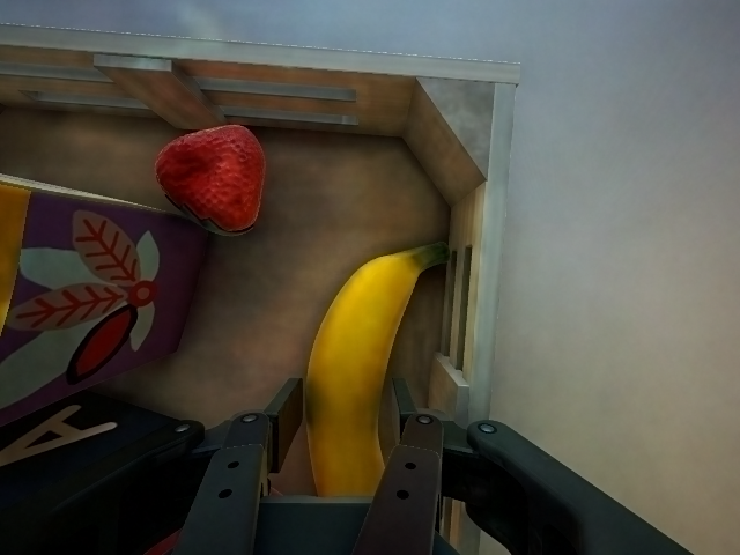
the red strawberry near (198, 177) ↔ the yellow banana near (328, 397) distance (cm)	11
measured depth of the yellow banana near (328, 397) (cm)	12
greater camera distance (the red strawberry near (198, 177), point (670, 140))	point (670, 140)
